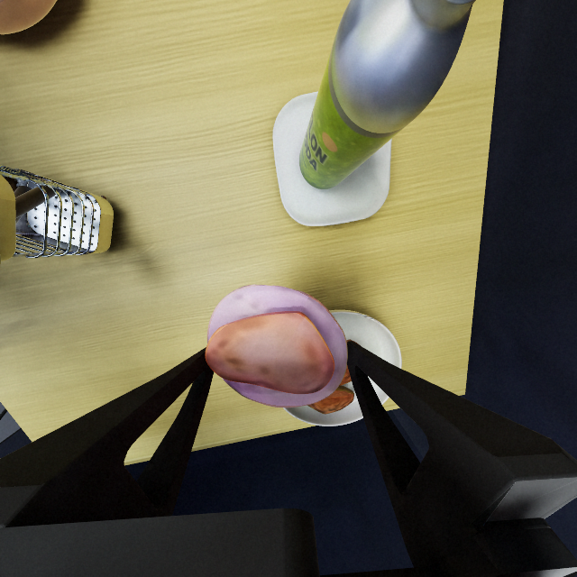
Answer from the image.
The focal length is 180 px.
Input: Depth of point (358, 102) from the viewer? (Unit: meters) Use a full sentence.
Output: In this image, the depth of point (358, 102) is roughly 0.093m.
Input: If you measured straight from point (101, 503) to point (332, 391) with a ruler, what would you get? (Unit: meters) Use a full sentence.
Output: A string stretched from point (101, 503) to point (332, 391) would measure 0.113m.
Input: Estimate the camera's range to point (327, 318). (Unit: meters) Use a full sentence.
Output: Relative to the camera, point (327, 318) sits at a depth of 0.100m.
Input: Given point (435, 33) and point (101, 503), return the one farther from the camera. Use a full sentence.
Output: Between point (435, 33) and point (101, 503), the more distant from the lens is point (435, 33).
